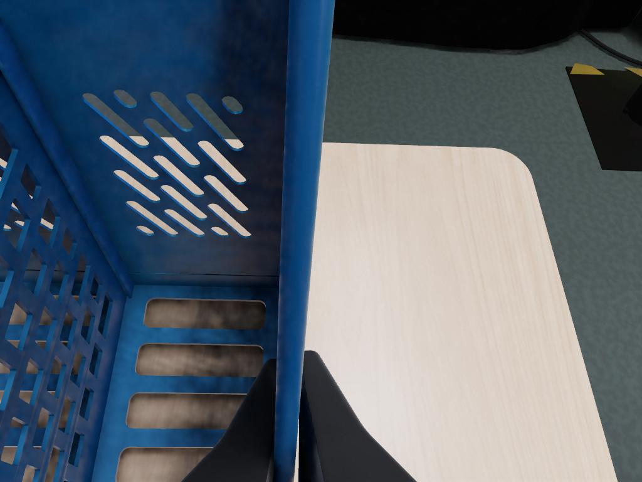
| measured depth of pixel <399, 267> | 11.8 inches. |
| pixel <96, 474> / pixel <399, 267> distance | 7.1 inches. |
| camera-nearest of pixel <96, 474> and pixel <511, 126> | Pixel <96, 474>. |
| pixel <488, 390> depth (from camera) | 10.5 inches. |
